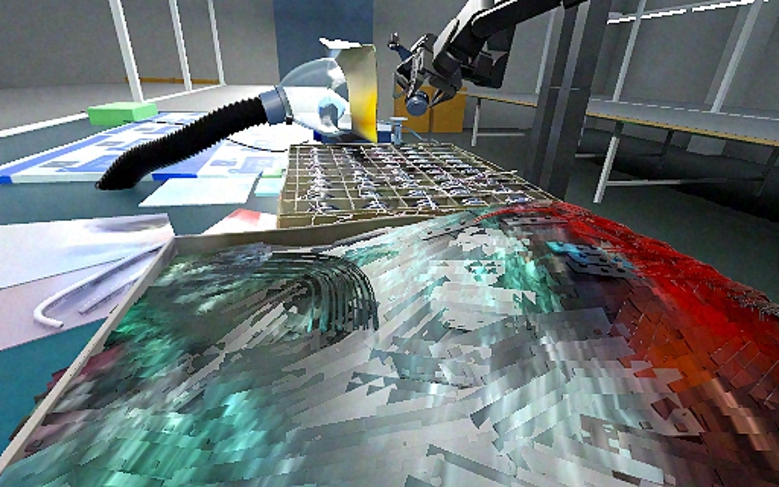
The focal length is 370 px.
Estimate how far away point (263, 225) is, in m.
0.456
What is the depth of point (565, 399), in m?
0.166
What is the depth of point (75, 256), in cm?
45.5
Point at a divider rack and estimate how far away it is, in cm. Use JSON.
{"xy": [431, 151], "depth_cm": 84.6}
